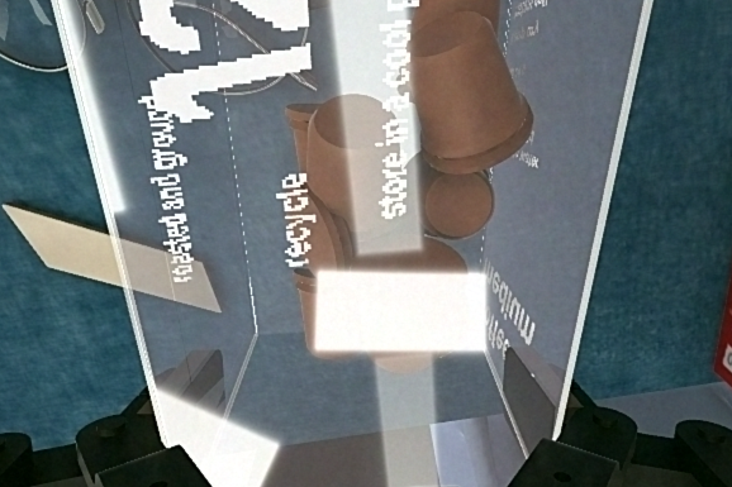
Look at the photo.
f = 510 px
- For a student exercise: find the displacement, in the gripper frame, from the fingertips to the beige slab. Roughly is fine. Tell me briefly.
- The beige slab is 12 cm left, 2 cm up and 8 cm forward.
